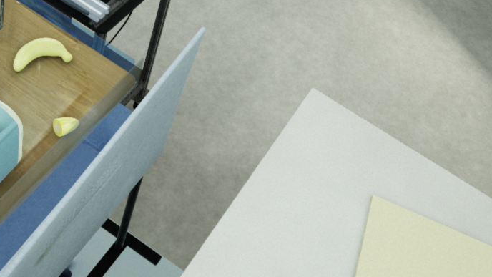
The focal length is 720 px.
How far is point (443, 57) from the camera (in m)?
2.58
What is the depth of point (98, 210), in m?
1.30
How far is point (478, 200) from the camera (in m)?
1.26
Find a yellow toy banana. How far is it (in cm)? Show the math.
Pixel: (40, 44)
Opposite edges: (15, 57), (65, 47)
Span in the image = √((65 − 15)² + (57 − 47)²) = 51 px
Real span ≈ 9.0 cm
Depth = focal length × real span / span in the image = 720 × 9.0 / 51 = 127.1 cm
